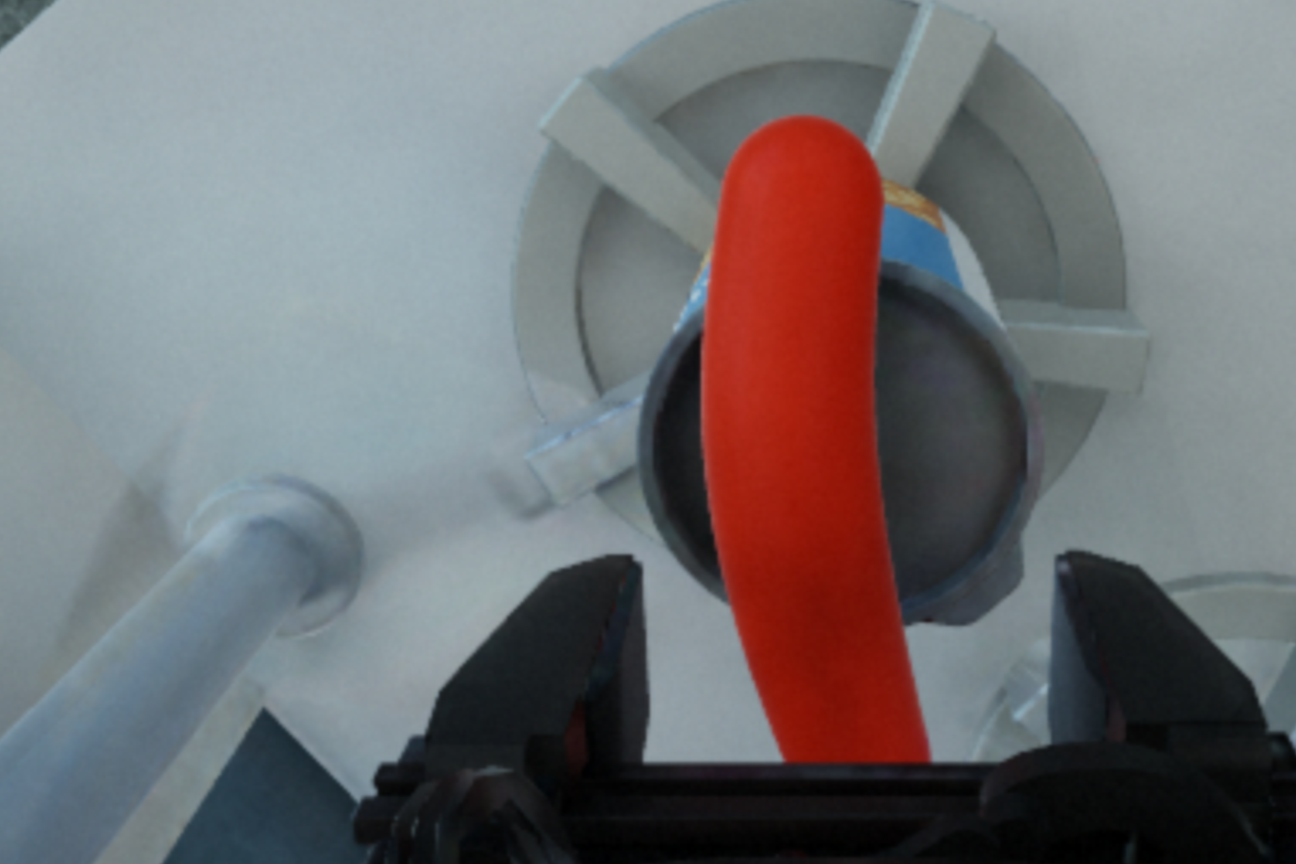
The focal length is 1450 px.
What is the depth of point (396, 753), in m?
0.355
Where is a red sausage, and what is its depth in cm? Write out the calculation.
Pixel: (807, 318)
Endpoints: (704, 451), (877, 437)
Size in pixels = √((877 - 704)² + (451 - 437)²) = 174 px
Physical size ≈ 2.4 cm
Depth = focal length × physical size / size in pixels = 1450 × 2.4 / 174 = 20.0 cm
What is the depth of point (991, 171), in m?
0.309
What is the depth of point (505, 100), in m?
0.303
